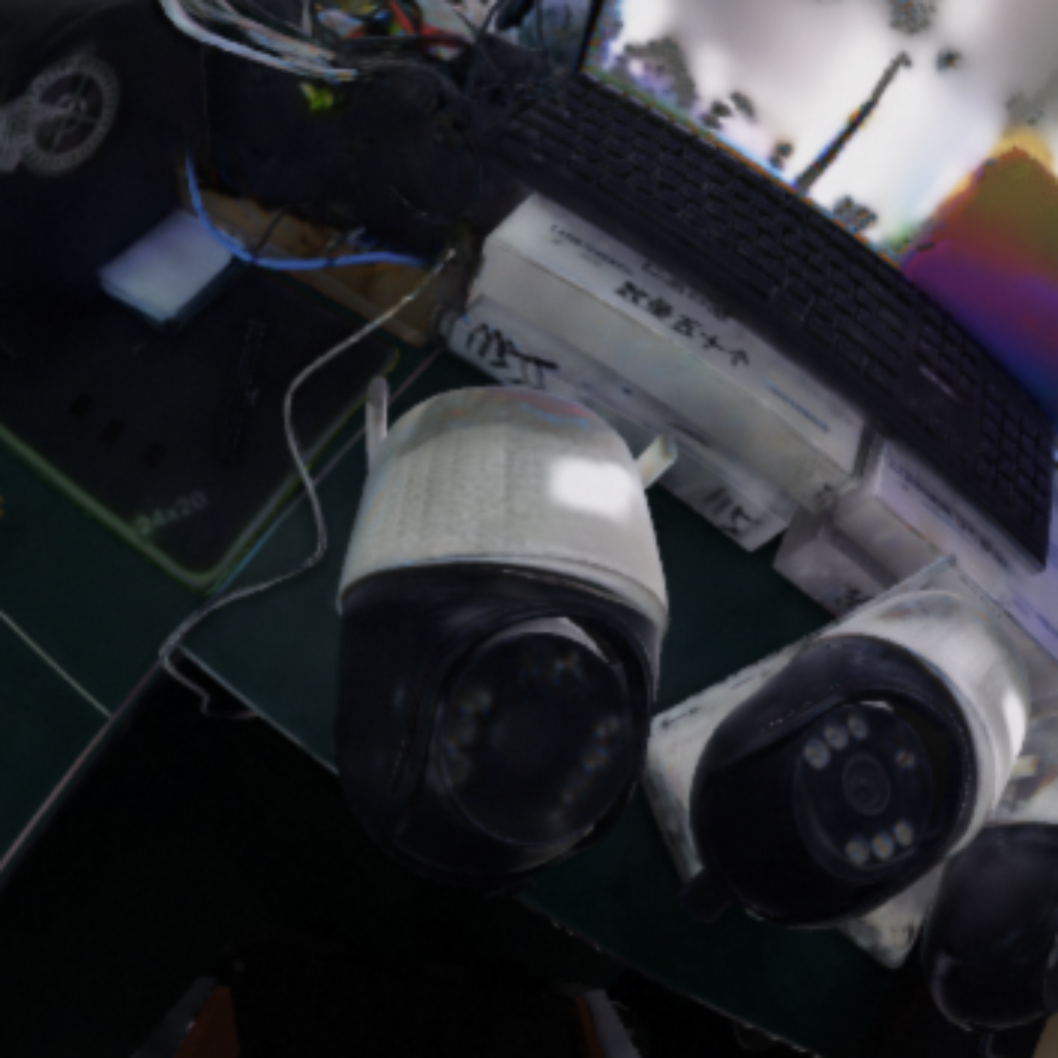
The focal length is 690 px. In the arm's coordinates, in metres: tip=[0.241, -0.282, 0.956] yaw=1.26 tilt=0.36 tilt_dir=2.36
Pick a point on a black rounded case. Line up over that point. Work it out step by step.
Black rounded case: at (43, 49)
Going straight down, the gripper lands at: (342, 830)
Gap right in the image ≈ -0.197 m
Gap up in the image ≈ 0.362 m
Image right, in the arm's axes = (cos(yaw), sin(yaw)) = (cos(1.26), sin(1.26)) = (0.306, 0.952)
Image up, in the arm's axes = (-sin(yaw), cos(yaw)) = (-0.952, 0.306)
Move = gap right × image right + gap up × image up = -0.197 × (0.306, 0.952) + 0.362 × (-0.952, 0.306) = (-0.405, -0.077) m
Target = tip + move = (0.241, -0.282) + (-0.405, -0.077) = (-0.164, -0.359) m
Length of the move = √((-0.405)² + (-0.077)²) = 0.412 m
Lined up already (within 0.02 m)? 0.412 ≥ 0.02, so no
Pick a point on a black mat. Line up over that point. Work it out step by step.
Black mat: at (169, 388)
Going straight down, the gripper lands at: (342, 830)
Gap right in the image ≈ -0.130 m
Gap up in the image ≈ 0.274 m
Image right, in the arm's axes = (cos(yaw), sin(yaw)) = (cos(1.26), sin(1.26)) = (0.306, 0.952)
Image up, in the arm's axes = (-sin(yaw), cos(yaw)) = (-0.952, 0.306)
Move = gap right × image right + gap up × image up = -0.130 × (0.306, 0.952) + 0.274 × (-0.952, 0.306) = (-0.301, -0.040) m
Target = tip + move = (0.241, -0.282) + (-0.301, -0.040) = (-0.060, -0.322) m
Length of the move = √((-0.301)² + (-0.040)²) = 0.304 m
Lined up already (within 0.02 m)? 0.304 ≥ 0.02, so no
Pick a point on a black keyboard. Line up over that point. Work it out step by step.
Black keyboard: at (642, 202)
Going straight down, the gripper lands at: (342, 830)
Gap right in the image ≈ 0.135 m
Gap up in the image ≈ 0.368 m
Image right, in the arm's axes = (cos(yaw), sin(yaw)) = (cos(1.26), sin(1.26)) = (0.306, 0.952)
Image up, in the arm's axes = (-sin(yaw), cos(yaw)) = (-0.952, 0.306)
Move = gap right × image right + gap up × image up = 0.135 × (0.306, 0.952) + 0.368 × (-0.952, 0.306) = (-0.309, 0.241) m
Target = tip + move = (0.241, -0.282) + (-0.309, 0.241) = (-0.068, -0.041) m
Length of the move = √((-0.309)² + 0.241²) = 0.392 m
Lined up already (within 0.02 m)? 0.392 ≥ 0.02, so no
